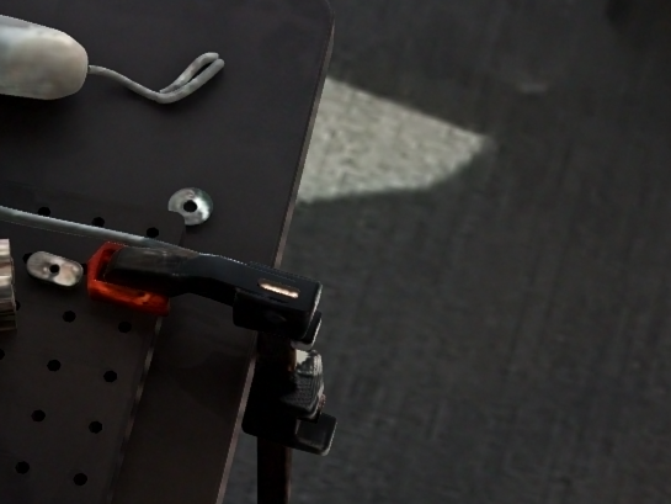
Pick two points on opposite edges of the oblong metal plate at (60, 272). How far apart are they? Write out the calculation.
True size ≈ 2.6 cm
Edge pixels: (27, 261), (82, 279)
Size in pixels = √((82 − 27)² + (279 − 261)²) = 58 px
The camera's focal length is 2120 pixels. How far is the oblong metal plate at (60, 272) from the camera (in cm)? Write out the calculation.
Distance = focal length × true size / size in pixels = 2120 × 2.6 / 58 = 95.0 cm
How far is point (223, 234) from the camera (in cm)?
97.5
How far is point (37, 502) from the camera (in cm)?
89.0
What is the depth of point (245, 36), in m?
1.035
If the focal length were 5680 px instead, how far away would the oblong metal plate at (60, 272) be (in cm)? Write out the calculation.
Distance = focal length × true size / size in pixels = 5680 × 2.6 / 58 = 254.6 cm
